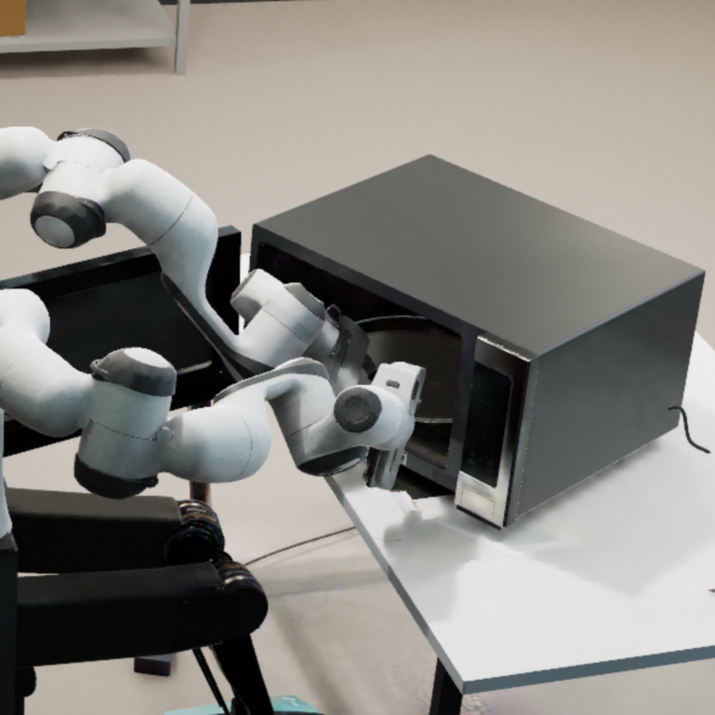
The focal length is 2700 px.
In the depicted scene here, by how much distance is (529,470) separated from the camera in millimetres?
4222

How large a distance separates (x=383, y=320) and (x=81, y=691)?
95.4 cm

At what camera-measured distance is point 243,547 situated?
5562 millimetres

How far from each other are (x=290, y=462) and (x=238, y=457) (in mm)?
2050

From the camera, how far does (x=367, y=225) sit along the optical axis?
4.455m

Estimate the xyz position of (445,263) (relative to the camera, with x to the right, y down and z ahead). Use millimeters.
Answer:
(141, -151, 4355)

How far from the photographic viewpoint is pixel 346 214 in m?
4.486

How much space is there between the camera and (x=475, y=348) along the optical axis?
163.14 inches

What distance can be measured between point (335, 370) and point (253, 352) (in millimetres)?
187

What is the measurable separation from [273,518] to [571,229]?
4.557 ft

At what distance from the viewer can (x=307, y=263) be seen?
455.7 centimetres

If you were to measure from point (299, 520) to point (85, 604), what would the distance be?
53.72 inches

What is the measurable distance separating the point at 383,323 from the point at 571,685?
3.045 feet

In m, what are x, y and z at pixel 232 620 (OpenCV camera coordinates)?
(-0.208, 0.437, 4.481)

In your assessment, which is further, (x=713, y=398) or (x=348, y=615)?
(x=348, y=615)

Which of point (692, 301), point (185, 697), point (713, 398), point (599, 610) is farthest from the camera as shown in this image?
point (185, 697)

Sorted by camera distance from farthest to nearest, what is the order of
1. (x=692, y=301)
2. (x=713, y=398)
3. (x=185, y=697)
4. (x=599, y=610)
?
(x=185, y=697) → (x=713, y=398) → (x=692, y=301) → (x=599, y=610)

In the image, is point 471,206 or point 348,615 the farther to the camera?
point 348,615

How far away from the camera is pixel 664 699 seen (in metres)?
5.215

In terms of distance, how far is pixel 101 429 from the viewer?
12.359 feet

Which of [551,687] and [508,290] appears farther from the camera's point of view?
[551,687]

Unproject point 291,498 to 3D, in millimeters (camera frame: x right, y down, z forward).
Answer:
(-140, 301, 5744)

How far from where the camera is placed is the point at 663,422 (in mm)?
4510
